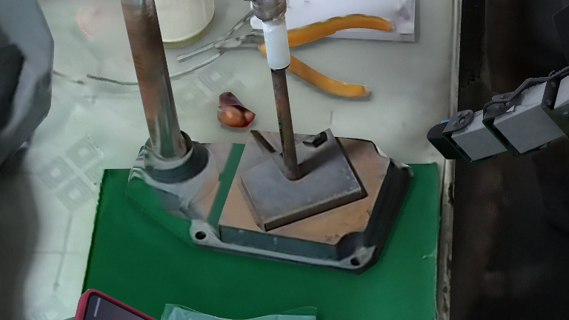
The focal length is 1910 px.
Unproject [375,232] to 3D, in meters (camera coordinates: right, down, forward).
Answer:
(0.069, 0.055, 1.455)

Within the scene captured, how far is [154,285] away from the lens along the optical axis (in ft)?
4.76

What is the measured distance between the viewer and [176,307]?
1397 mm

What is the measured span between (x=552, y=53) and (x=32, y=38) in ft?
2.19

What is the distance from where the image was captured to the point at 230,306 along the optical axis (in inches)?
56.34

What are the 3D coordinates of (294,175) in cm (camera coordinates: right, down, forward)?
(0.8, 1.2, 145.2)

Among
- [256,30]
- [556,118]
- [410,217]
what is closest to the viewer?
[556,118]

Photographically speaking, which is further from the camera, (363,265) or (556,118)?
(363,265)

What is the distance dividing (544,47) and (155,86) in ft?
2.23

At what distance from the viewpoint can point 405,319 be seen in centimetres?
140.9

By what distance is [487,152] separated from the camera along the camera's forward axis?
1355 millimetres

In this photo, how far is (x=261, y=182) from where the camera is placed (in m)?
1.46

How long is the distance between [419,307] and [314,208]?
109 mm

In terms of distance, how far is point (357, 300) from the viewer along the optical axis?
1.42 metres

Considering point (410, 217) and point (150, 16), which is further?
point (410, 217)

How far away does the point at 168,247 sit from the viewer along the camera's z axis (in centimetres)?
147.4

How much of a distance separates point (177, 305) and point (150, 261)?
0.08 m

